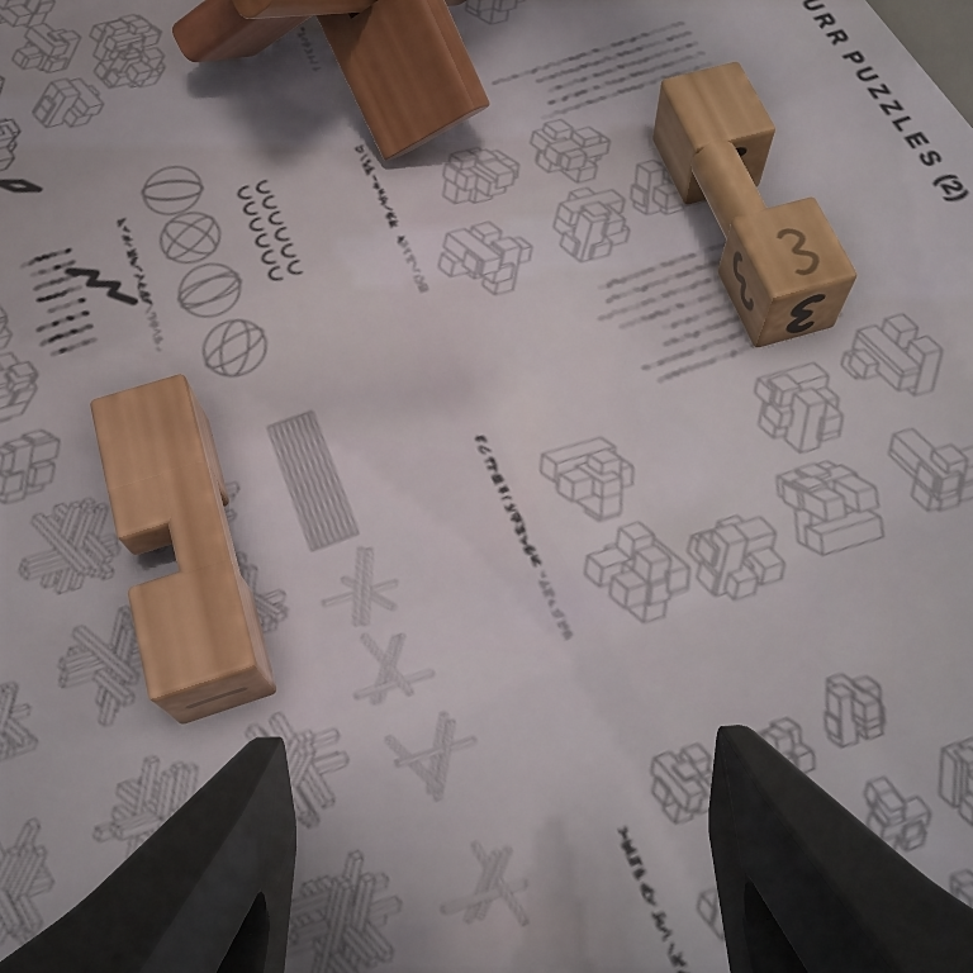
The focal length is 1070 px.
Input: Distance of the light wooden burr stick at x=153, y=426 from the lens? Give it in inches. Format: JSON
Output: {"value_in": 7.9}
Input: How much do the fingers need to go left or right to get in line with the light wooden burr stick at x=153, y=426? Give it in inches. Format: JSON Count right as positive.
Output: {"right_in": -2.5}
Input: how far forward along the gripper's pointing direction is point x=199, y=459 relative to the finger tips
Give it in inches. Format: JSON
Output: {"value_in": 3.7}
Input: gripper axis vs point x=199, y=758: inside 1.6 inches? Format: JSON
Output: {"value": false}
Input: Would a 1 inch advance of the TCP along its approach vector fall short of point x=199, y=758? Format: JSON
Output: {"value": true}
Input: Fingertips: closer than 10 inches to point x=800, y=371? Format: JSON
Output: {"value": true}
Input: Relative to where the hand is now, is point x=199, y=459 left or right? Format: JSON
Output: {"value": "left"}
